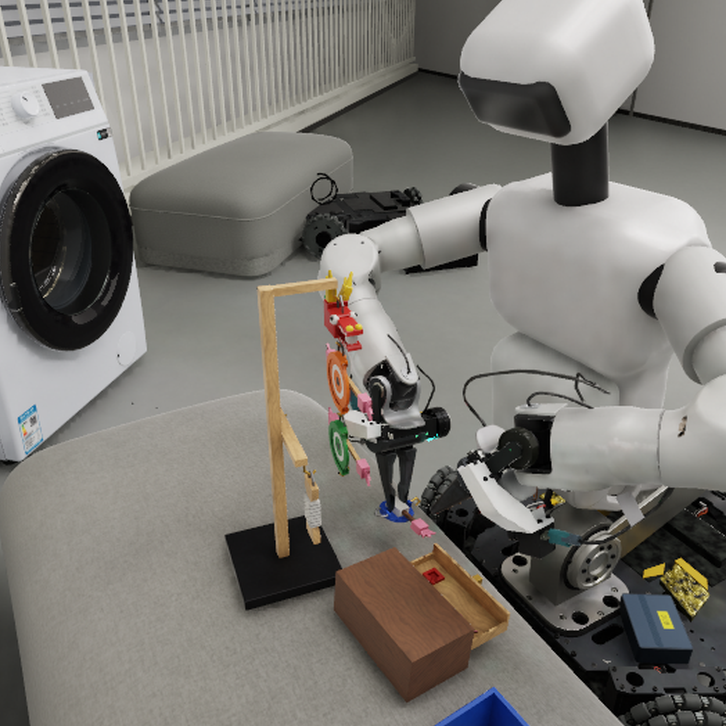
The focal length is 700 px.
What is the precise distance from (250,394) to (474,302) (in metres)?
1.389

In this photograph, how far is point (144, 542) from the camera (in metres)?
0.954

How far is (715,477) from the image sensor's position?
1.859 feet

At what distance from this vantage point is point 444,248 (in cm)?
95.1

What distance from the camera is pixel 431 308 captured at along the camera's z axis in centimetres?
250.8

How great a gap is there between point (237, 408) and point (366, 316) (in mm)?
462

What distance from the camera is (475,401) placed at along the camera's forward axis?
196.0cm

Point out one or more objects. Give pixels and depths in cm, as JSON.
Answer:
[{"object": "chest", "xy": [437, 604], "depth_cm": 77.1}, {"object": "stand", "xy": [284, 546], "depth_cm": 88.4}, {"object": "washing machine door", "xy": [79, 207], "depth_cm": 168.2}]

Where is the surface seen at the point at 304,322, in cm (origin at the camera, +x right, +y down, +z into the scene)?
(-20.1, -14.0, 240.3)

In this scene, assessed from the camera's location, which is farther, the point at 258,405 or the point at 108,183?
the point at 108,183

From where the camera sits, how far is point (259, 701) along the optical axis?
0.737 meters

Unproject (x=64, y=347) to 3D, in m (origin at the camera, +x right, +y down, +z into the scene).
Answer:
(-0.708, -0.038, 1.676)

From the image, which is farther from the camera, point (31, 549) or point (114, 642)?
point (31, 549)

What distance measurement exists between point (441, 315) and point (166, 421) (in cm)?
139.6

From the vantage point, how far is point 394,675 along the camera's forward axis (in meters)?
0.738

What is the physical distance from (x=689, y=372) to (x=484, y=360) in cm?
148.9

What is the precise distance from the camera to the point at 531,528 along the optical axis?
0.668 meters

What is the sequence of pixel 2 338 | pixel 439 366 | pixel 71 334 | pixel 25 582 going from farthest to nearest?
pixel 439 366
pixel 71 334
pixel 2 338
pixel 25 582
